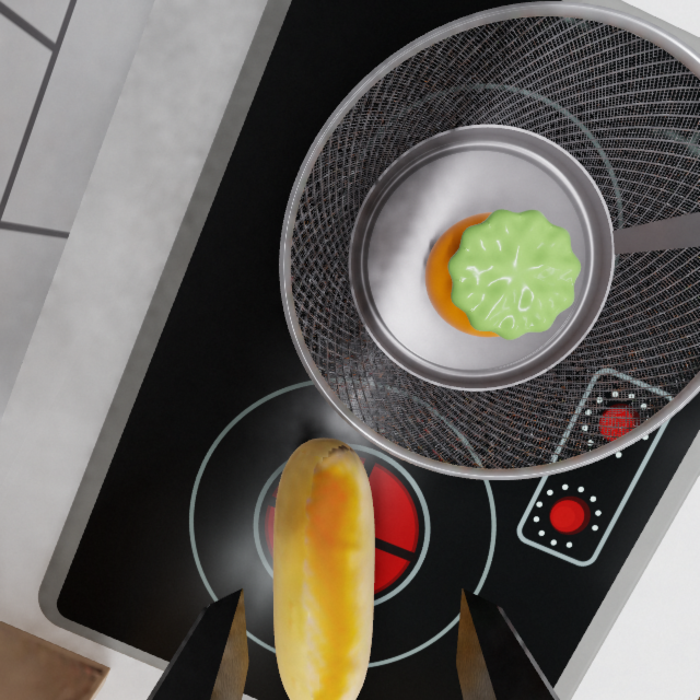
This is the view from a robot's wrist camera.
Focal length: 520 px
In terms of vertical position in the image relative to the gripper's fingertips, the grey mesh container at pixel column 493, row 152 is further up.
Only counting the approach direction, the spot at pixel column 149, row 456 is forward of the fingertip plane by 7.2 cm.
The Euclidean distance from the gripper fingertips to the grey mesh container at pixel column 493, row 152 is 15.5 cm.
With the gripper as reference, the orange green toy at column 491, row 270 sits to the right.
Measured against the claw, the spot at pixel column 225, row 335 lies left.
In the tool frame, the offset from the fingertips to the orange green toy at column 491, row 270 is 3.6 cm to the right, 8.8 cm up and 2.9 cm forward.
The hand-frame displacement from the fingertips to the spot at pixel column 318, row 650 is 1.1 cm to the left, 3.9 cm down and 2.8 cm forward.
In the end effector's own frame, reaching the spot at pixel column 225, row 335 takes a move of 4.7 cm to the left, 5.5 cm up and 8.0 cm forward.
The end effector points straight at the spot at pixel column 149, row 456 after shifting 7.8 cm to the left and 0.9 cm up.
